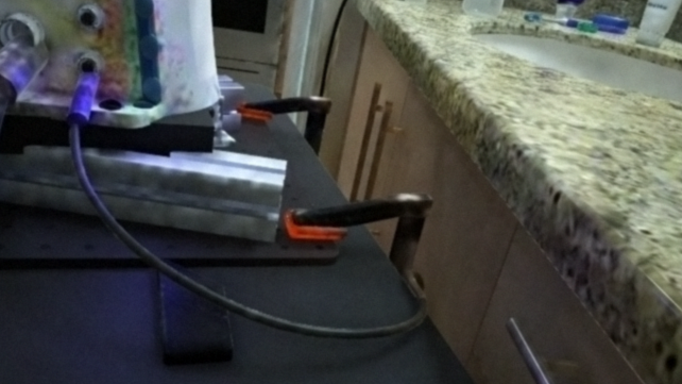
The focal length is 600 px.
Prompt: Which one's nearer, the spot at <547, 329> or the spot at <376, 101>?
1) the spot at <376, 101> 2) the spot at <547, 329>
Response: 2

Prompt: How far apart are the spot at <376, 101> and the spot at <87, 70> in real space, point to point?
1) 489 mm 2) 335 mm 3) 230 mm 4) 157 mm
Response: 1

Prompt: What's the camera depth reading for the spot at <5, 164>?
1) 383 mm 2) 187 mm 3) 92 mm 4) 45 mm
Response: 1

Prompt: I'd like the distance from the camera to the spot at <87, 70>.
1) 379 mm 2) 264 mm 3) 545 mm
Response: 1

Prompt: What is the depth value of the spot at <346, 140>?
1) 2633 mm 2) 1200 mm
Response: 2

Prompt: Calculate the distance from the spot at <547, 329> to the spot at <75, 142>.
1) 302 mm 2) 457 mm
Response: 1

